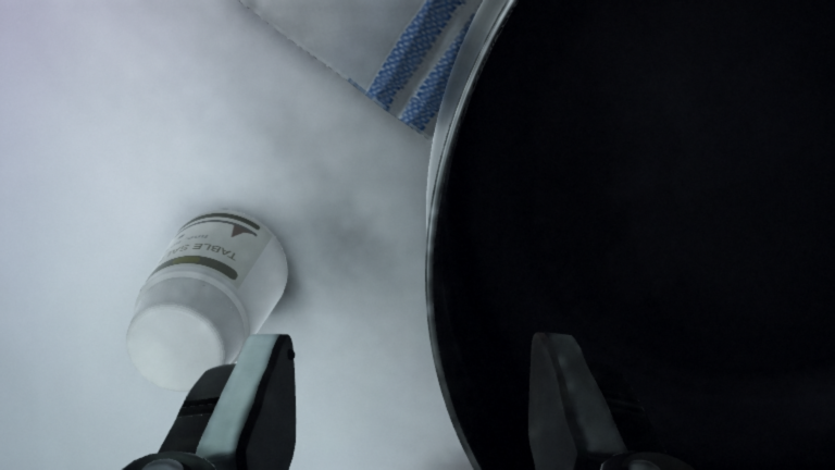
Prompt: Determine the left-right offset of the small white bottle @ <237, 261> from the fingertips. (in millimetres) Count left as positive.
Response: +58

Prompt: How far is the point at <807, 20> from the end effector fingertips (millimetres)?
Response: 198

Prompt: what correction lines the end effector up with the point at <345, 135>? horizontal and vertical
(in millimetres) Use signs: + is left and up.
Response: (+24, +10)

